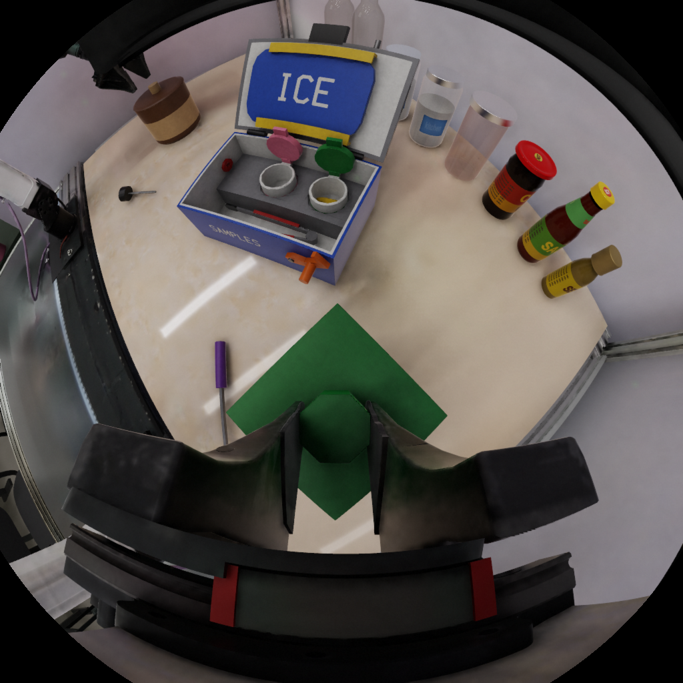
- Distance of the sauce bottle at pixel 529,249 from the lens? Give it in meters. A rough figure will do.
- 0.33 m.
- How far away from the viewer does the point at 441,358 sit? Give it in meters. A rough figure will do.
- 0.34 m.
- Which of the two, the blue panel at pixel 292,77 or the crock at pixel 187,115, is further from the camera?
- The crock.
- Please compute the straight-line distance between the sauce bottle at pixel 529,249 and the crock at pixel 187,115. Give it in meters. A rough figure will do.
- 0.66 m.
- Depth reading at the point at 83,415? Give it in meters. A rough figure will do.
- 0.32 m.
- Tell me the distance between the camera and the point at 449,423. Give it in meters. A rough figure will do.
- 0.33 m.
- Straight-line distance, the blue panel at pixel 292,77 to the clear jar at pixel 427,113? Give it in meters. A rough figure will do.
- 0.22 m.
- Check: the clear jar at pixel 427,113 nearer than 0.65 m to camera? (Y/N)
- Y.
